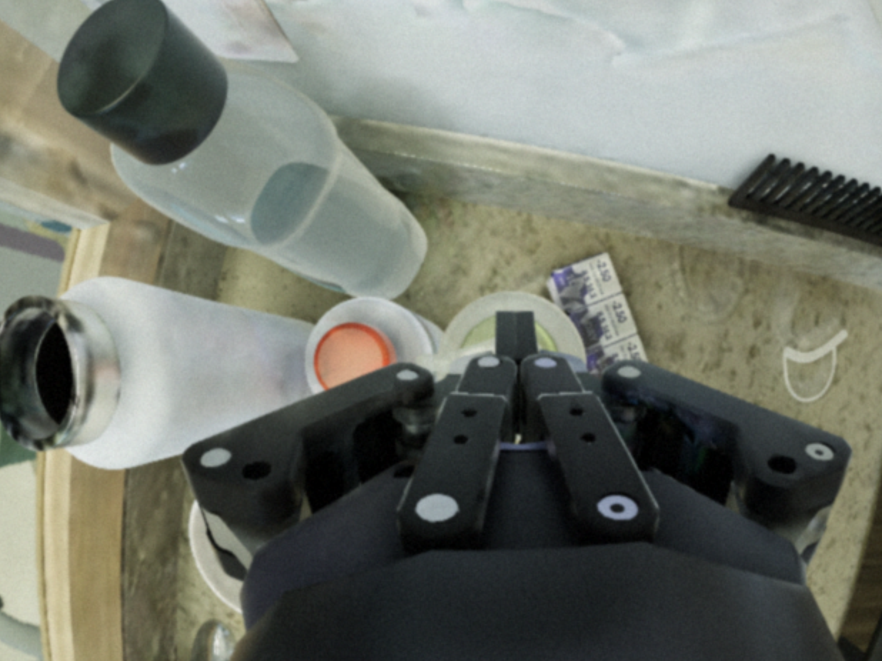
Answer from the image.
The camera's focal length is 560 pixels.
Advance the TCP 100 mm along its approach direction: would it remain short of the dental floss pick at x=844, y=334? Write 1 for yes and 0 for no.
1
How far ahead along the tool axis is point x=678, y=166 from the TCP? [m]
About 0.15 m, forward only.
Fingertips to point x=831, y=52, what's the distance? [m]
I estimate 0.15 m.
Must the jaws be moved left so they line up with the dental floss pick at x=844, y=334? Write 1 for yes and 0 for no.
0
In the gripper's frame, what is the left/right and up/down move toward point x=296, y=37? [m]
Go 0.10 m left and 0.11 m up.
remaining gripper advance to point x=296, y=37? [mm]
Roughly 100 mm ahead of the tips.
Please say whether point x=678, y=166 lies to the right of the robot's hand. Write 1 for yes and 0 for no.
1
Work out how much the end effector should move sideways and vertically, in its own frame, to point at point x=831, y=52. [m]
It's 0.12 m right and 0.10 m up.
